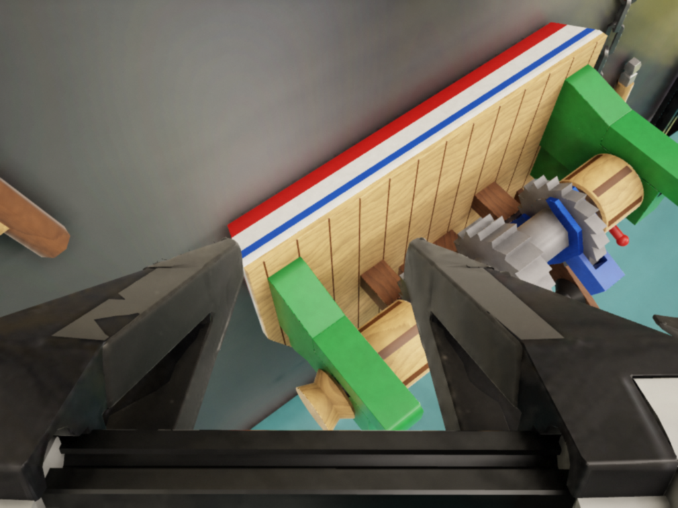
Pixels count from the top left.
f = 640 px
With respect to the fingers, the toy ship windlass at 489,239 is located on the right.
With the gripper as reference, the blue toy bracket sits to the right.
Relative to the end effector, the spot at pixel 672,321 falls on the right.
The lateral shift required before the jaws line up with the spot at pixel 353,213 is 13mm right.
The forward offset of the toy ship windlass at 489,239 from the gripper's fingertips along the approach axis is 171mm.
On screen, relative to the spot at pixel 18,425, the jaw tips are higher.
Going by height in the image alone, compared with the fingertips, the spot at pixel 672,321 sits lower.
